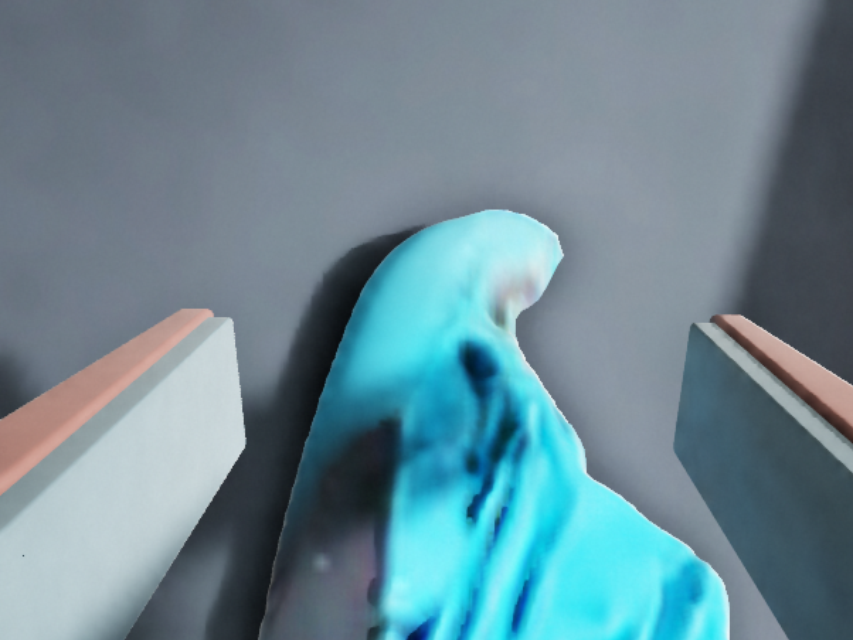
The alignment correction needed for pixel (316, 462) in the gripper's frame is 2.6cm left and 2.3cm down.
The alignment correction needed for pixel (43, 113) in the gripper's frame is 8.2cm left and 3.5cm up.
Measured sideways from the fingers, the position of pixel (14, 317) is 8.9cm left.
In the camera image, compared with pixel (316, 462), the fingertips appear higher.
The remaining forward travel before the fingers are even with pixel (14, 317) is 3.9cm.
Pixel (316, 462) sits 13.4cm from the camera.
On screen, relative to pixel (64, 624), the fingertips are higher.
